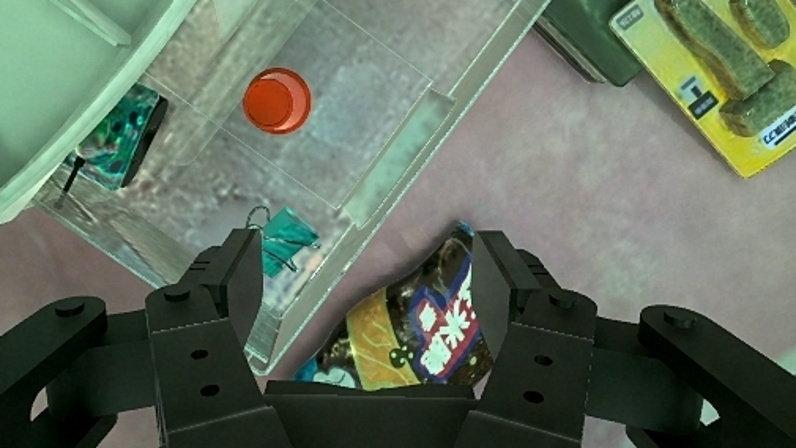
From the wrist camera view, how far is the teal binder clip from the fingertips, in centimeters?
about 11.5 centimeters
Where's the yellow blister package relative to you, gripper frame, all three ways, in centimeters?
right 23.9 centimeters, up 3.6 centimeters, forward 22.3 centimeters
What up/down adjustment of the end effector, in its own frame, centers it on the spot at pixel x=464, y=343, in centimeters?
down 15.1 centimeters
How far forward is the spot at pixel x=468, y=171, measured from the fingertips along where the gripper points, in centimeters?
about 25.0 centimeters
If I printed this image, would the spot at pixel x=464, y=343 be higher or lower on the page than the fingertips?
lower
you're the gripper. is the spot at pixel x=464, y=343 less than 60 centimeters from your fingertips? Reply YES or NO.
YES
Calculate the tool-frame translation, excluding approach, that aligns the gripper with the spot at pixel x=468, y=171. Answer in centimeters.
right 7.4 centimeters, down 3.7 centimeters
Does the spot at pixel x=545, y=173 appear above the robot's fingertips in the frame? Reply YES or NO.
YES
